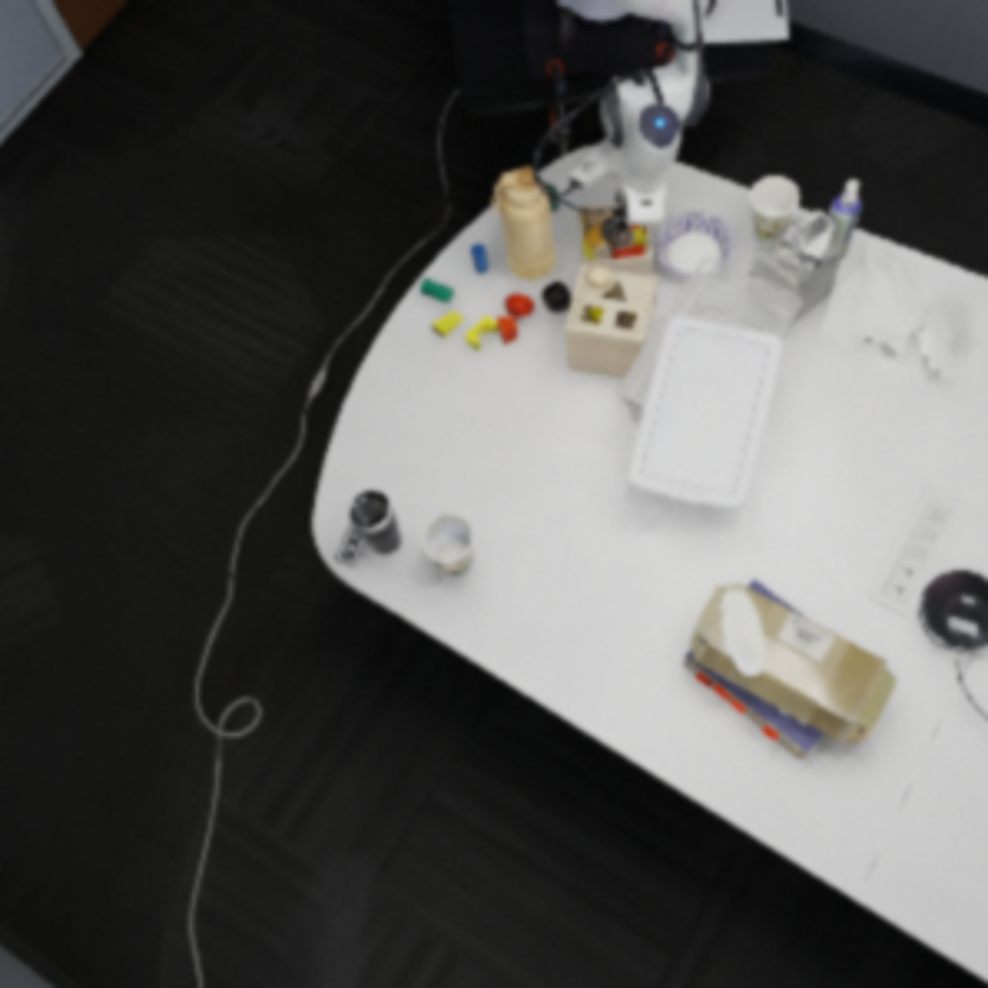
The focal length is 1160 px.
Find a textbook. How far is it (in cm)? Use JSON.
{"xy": [764, 714], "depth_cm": 183.5}
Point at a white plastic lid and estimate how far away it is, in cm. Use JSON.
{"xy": [714, 389], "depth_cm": 197.6}
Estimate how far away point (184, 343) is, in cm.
310.0
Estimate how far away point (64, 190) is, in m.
3.34
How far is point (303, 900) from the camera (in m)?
2.52
